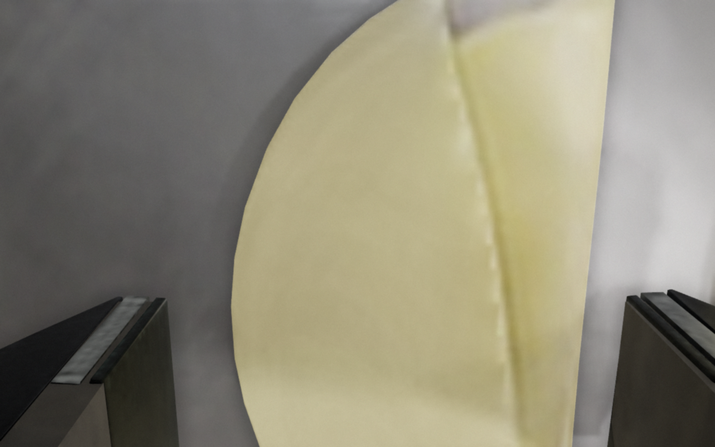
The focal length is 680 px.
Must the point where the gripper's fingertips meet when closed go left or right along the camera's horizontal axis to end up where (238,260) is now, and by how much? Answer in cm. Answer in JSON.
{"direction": "left", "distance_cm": 1.9}

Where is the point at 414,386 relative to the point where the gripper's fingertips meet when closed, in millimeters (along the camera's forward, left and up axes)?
(-5, -3, 1)

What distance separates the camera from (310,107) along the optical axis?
0.078 metres

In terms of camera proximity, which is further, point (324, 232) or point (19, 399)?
point (324, 232)

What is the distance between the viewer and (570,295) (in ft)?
0.263

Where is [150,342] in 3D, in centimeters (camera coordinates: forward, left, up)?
(7.5, 2.3, -1.3)

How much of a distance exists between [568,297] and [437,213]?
0.062 feet

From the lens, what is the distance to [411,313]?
80 millimetres

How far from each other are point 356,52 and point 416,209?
0.75 inches

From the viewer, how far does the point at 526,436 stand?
0.279 ft

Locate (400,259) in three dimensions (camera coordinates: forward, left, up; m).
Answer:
(0.079, -0.005, -0.004)

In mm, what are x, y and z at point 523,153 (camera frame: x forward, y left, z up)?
(76, -19, 8)

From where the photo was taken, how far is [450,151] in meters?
0.077

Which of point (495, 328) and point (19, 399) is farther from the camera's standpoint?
point (495, 328)

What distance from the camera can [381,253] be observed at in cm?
7.9

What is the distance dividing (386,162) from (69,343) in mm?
39

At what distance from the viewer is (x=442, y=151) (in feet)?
0.252

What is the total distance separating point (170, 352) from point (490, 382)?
0.039 meters

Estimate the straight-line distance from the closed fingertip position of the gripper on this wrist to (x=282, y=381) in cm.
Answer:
1.4

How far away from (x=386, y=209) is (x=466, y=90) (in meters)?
0.016

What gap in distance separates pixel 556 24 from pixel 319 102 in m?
0.027

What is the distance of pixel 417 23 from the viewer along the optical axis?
0.076 m

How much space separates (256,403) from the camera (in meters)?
0.089
